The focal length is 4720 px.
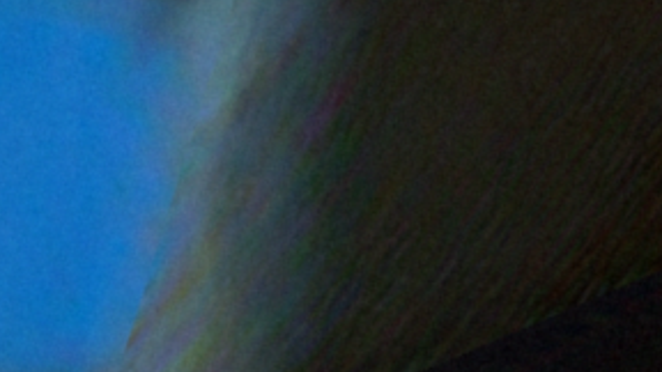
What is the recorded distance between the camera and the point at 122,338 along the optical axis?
517mm

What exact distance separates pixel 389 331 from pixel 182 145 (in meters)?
0.084

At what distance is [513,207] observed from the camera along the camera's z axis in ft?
1.897

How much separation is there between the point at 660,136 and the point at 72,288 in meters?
0.111

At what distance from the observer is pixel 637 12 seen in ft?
1.845

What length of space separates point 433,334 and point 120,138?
0.310ft

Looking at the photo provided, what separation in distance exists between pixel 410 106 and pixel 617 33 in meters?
0.041

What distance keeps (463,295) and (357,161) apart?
0.198 feet

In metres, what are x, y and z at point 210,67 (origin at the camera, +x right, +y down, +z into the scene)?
(-0.013, -0.012, 0.490)

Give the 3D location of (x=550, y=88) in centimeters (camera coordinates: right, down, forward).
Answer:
(2.6, -1.2, 55.7)

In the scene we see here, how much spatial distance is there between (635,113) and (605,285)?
0.047m

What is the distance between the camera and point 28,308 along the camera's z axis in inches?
20.75

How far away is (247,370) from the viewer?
0.546 meters

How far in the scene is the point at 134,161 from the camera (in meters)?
0.504

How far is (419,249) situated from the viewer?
562mm

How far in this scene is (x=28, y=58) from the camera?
51.0 cm

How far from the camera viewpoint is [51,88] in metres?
0.509

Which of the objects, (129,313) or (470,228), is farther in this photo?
(470,228)

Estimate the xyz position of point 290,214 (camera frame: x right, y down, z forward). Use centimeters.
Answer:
(-0.4, 0.3, 52.6)
